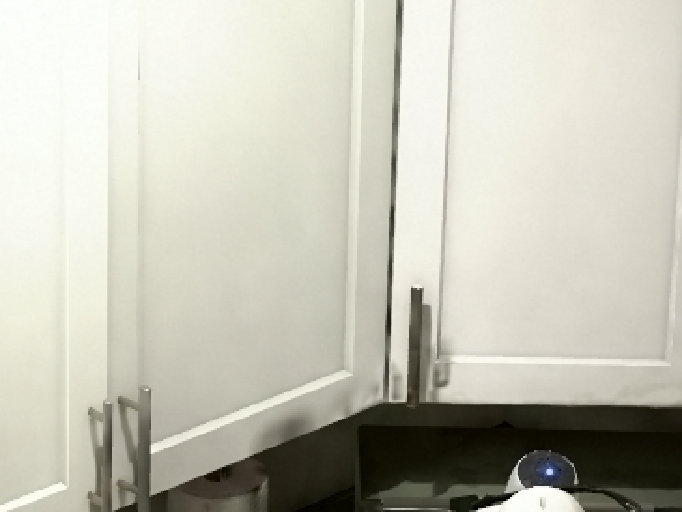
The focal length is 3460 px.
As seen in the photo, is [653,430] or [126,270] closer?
[126,270]

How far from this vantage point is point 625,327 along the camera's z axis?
421.4 cm

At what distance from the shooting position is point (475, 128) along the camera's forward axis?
4.110 metres

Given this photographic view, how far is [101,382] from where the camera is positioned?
3861 millimetres

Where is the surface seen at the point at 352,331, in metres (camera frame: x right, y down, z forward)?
(0.013, 0.091, 4.159)

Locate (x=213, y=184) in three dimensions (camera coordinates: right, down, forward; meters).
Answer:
(-0.144, -0.081, 3.922)

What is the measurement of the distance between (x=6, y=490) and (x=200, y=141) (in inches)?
17.59

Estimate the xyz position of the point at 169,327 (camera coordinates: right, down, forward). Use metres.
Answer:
(-0.195, 0.082, 3.939)

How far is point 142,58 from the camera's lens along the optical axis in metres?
3.783

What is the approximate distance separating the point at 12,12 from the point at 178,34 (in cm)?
25.8

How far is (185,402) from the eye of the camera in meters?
3.996

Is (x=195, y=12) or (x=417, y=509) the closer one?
(x=195, y=12)

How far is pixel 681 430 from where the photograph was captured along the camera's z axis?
186.37 inches

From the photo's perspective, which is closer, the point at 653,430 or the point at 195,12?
the point at 195,12

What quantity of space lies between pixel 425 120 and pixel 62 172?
0.547 m

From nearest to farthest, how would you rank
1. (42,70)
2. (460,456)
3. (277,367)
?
(42,70), (277,367), (460,456)

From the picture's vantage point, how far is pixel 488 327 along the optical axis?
165.77 inches

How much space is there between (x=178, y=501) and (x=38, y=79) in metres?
0.818

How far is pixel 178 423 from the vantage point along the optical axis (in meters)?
3.997

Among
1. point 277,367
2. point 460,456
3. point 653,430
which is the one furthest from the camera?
point 653,430

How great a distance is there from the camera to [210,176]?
3914mm

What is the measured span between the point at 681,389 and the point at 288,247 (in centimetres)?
54.3

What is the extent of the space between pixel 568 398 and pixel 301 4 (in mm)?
638
